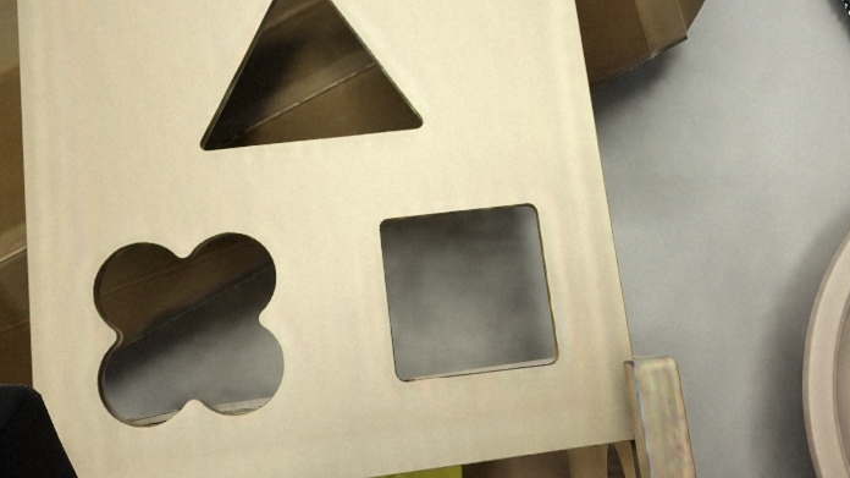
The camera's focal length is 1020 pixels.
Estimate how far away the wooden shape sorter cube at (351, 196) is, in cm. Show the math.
Actual size ≈ 12.5 cm
Endpoints: (25, 227), (603, 173)
Apparent size = √((603 − 25)² + (227 − 173)²) = 581 px
Depth = focal length × actual size ÷ apparent size = 1020 × 12.5 ÷ 581 = 21.9 cm
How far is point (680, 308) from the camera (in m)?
0.349
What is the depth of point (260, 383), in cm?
33.7
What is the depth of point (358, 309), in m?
0.217
